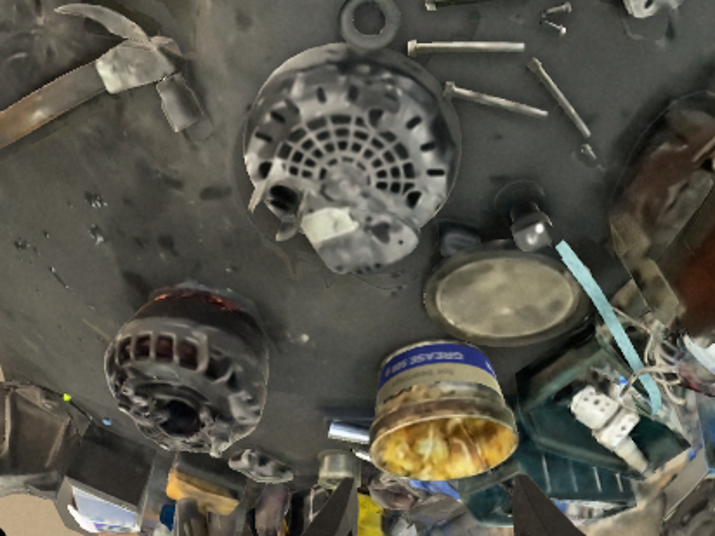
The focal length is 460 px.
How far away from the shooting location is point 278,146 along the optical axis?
242mm

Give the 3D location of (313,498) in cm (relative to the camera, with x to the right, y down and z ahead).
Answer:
(-6.4, 30.1, 55.0)

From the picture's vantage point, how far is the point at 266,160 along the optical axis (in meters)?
0.249

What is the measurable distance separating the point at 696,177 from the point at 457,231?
0.146 metres

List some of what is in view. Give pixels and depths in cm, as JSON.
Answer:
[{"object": "grease tub", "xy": [410, 422], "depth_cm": 31.6}, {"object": "oval disc", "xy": [486, 311], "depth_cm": 32.4}]

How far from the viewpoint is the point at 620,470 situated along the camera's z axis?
37.6cm

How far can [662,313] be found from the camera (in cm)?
20.9

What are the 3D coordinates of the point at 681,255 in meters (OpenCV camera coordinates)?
(0.175, -0.002, 0.207)

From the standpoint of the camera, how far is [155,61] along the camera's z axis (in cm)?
20.7

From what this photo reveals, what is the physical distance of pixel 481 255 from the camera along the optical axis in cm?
27.6

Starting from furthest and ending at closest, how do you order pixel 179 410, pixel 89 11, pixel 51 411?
pixel 51 411 > pixel 179 410 > pixel 89 11

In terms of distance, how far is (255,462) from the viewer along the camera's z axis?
51.4cm

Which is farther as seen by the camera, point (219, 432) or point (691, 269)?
point (219, 432)

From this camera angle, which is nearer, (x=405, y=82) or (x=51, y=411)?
(x=405, y=82)

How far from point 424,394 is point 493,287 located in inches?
3.78

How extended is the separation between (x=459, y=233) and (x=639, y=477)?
339 mm

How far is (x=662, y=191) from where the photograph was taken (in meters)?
0.209

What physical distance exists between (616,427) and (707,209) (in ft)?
0.802
